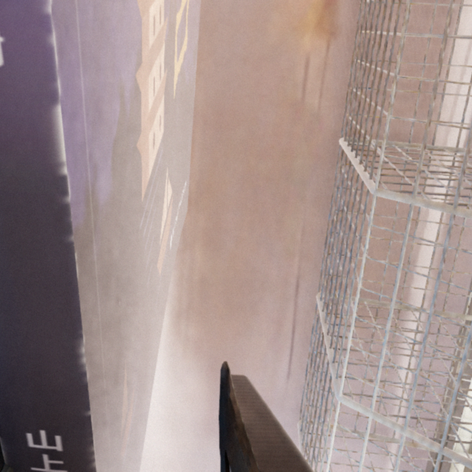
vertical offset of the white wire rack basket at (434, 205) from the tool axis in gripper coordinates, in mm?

down: 31 millimetres

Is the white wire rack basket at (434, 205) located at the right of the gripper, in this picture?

yes

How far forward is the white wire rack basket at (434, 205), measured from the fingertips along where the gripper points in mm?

134 millimetres

